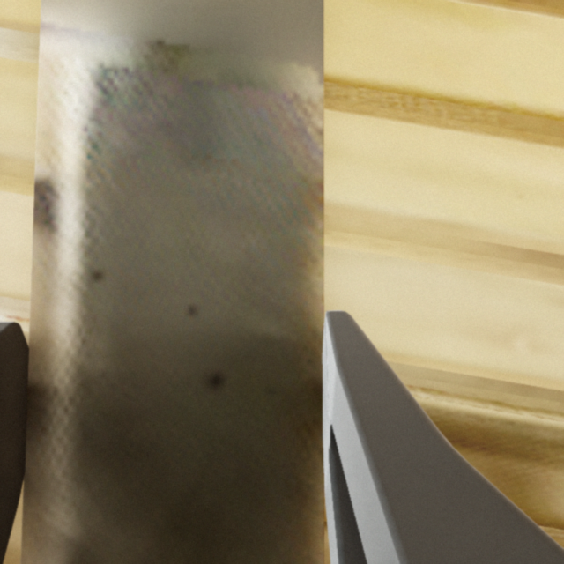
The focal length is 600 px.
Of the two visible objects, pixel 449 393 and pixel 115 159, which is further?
pixel 449 393

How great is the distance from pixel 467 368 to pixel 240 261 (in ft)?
0.229

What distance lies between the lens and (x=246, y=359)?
86mm

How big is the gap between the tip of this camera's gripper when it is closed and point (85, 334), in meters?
0.013

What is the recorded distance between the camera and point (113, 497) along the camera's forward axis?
0.084m

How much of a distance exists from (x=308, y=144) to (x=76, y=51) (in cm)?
3.8

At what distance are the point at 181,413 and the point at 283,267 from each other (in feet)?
0.084

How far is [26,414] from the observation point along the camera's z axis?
0.281 ft

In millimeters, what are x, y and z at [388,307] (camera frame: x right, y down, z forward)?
(24, 6, 133)

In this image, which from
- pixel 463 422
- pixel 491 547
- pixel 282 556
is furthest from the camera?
pixel 463 422

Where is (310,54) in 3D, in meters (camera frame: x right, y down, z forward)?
(0.004, -0.034, 0.089)

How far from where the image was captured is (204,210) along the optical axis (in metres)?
0.087

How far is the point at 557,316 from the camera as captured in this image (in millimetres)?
133

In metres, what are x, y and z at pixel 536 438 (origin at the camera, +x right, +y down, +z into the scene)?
(0.056, 0.035, 0.132)

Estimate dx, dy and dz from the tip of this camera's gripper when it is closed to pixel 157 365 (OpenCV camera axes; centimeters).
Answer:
(-0.3, 0.2, 0.0)

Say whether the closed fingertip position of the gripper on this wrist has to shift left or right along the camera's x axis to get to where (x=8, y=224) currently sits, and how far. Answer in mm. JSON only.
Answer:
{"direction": "left", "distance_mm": 46}

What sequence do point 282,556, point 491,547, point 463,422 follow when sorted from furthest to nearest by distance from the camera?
point 463,422
point 282,556
point 491,547

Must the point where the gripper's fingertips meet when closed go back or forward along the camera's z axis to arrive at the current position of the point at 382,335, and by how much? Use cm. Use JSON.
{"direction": "forward", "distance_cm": 4.7}

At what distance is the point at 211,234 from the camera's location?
0.286ft

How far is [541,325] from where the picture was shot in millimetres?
133

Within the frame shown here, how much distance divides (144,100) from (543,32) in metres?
0.098

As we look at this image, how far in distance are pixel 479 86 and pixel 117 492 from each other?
113mm

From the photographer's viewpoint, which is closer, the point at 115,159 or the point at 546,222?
the point at 115,159

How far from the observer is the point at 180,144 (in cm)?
8.8

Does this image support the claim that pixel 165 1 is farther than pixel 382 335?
No

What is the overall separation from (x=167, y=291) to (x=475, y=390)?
0.081 metres

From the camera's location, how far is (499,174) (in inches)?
5.30
